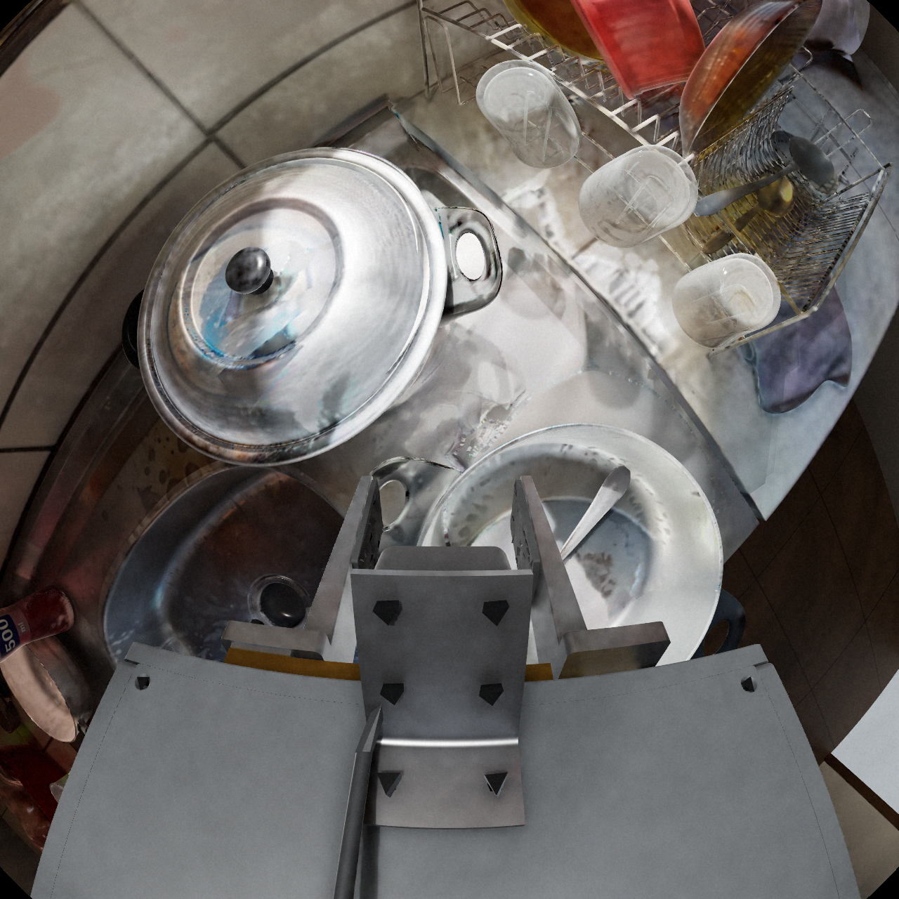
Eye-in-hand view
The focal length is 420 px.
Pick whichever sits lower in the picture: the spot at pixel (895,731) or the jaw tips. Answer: the spot at pixel (895,731)
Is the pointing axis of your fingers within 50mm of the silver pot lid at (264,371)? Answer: no
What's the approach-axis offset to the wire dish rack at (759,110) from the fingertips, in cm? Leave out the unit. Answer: 19.5
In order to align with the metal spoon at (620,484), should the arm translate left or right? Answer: right
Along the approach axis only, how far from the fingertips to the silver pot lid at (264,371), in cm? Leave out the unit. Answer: 7.8
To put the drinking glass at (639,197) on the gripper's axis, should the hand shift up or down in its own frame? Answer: up
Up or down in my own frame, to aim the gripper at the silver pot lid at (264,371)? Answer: up
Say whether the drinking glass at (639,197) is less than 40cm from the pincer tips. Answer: yes
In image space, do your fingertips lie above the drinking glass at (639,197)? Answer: no
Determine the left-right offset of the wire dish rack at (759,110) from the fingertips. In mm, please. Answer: right by 266
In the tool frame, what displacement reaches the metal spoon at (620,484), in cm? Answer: right by 14.5, down by 9.5 and forward by 14.4
